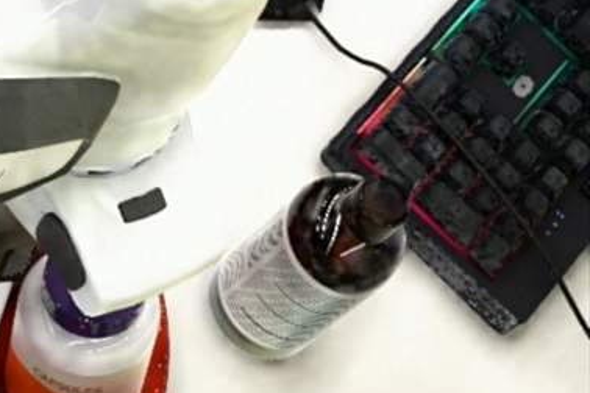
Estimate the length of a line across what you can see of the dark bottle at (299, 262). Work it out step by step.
Actual size ≈ 5.8 cm
Edges: (264, 221), (344, 315)
Size in pixels = √((344 - 264)² + (315 - 221)²) = 123 px
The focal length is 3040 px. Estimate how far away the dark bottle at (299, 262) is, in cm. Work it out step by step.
Depth = focal length × actual size / size in pixels = 3040 × 5.8 / 123 = 143.3 cm
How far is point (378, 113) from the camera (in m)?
1.54
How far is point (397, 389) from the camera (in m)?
1.50
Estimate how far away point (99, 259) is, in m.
1.16
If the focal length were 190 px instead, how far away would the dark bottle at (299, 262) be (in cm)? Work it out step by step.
Depth = focal length × actual size / size in pixels = 190 × 5.8 / 123 = 9.0 cm
